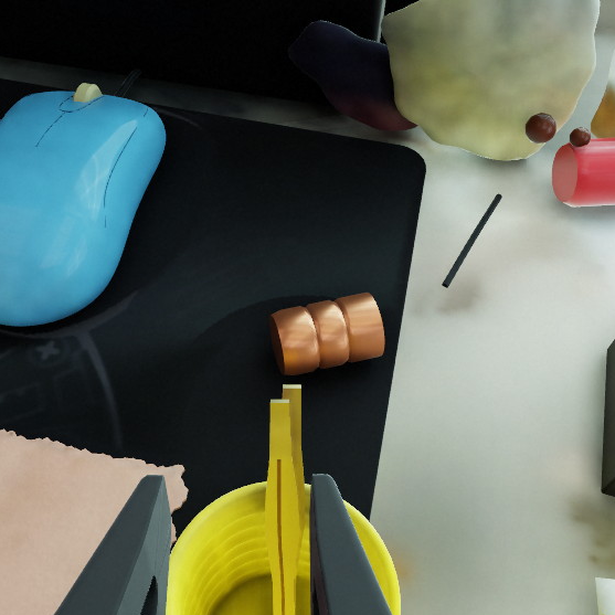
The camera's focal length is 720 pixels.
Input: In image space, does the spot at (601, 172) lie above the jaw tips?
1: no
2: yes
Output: 2
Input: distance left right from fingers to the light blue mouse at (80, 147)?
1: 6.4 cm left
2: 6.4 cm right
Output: 1
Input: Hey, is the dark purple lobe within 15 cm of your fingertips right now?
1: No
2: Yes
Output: 1
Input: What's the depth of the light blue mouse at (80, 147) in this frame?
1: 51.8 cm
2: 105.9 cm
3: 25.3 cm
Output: 3
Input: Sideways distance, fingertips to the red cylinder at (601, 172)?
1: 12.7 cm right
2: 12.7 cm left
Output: 1
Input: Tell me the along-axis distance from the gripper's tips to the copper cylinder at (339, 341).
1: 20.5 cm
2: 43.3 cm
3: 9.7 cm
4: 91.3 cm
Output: 3
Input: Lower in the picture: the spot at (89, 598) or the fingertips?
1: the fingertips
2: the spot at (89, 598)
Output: 2
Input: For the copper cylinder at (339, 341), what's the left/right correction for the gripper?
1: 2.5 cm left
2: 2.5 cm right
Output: 2
